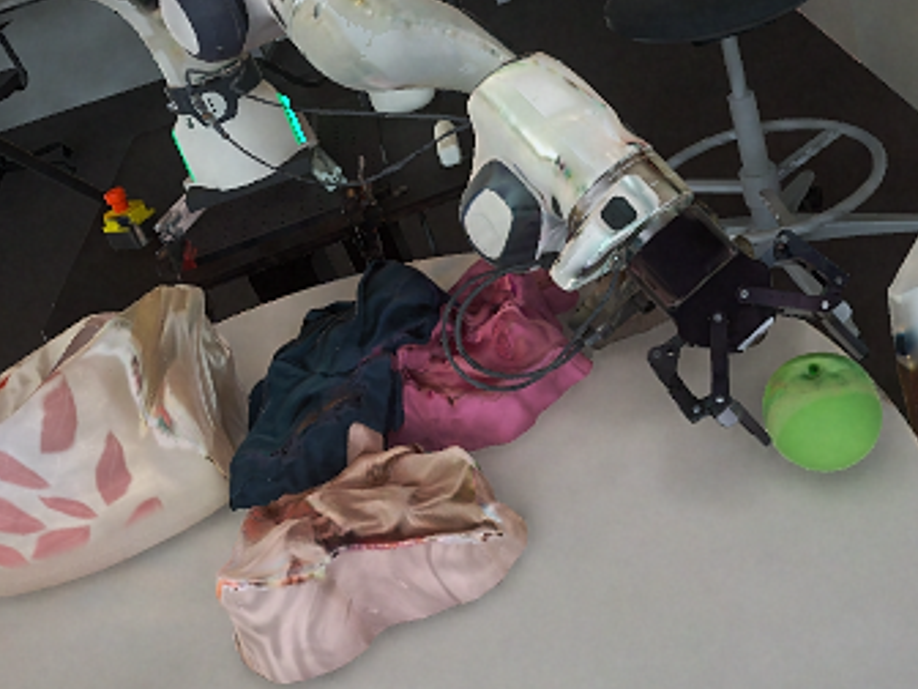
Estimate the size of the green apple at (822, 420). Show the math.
Real size ~ 8.0 cm
Endpoints: (822, 352), (822, 472)
Size in the image = 472 - 352 = 120 px
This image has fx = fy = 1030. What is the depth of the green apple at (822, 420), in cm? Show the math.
Depth = focal length * real size / size in the image = 1030 * 8.0 / 120 = 68.7 cm
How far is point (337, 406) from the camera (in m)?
0.854
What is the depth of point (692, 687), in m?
0.601
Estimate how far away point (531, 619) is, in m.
0.681
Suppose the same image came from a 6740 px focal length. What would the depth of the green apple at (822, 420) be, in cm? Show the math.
Depth = focal length * real size / size in the image = 6740 * 8.0 / 120 = 449.3 cm
